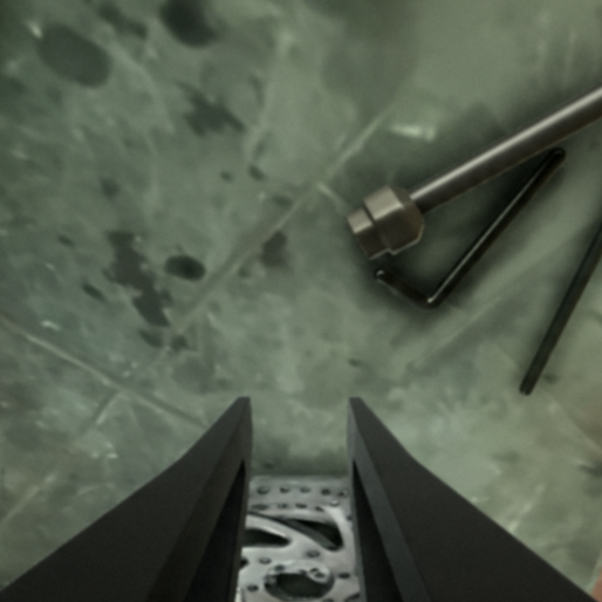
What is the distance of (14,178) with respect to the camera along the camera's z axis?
0.147 m

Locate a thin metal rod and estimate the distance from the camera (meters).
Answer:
(599,250), 0.149 meters

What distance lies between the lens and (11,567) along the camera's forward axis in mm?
246

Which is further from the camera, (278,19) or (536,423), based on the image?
(536,423)

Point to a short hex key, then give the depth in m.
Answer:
(464, 264), 0.153 m

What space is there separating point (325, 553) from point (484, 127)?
205mm

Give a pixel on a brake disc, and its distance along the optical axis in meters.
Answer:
[336,561], 0.231 meters

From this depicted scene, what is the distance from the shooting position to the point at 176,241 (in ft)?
0.515

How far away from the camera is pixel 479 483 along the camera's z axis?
0.213 m

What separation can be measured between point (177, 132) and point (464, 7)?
0.088m

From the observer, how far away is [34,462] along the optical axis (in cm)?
20.9

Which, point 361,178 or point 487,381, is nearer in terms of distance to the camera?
point 361,178

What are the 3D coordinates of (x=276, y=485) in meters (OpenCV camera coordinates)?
(-0.010, 0.082, 0.206)

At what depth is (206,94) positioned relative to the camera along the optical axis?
134 millimetres

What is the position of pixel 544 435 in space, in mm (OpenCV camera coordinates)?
(107, 59, 197)

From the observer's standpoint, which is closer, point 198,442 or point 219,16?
point 198,442

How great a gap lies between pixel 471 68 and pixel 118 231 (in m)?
0.120

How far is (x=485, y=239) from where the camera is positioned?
148mm

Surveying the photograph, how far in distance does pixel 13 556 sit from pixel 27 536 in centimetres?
1.9

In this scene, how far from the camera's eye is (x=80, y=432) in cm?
20.1
